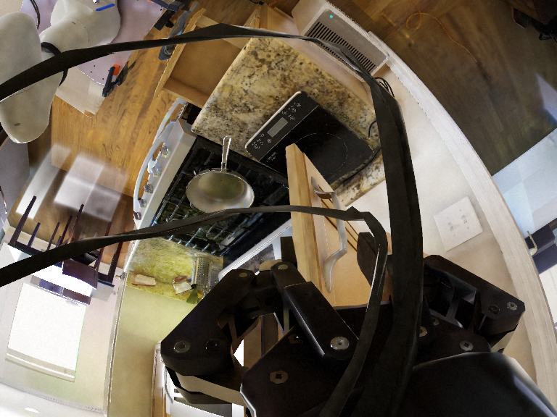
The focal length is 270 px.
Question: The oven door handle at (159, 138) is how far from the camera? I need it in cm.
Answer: 97.6 cm

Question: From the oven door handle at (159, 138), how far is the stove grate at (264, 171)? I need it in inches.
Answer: 17.1 in

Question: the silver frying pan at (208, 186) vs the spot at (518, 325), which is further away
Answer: the silver frying pan at (208, 186)

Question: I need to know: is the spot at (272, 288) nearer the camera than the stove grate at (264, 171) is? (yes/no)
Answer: yes

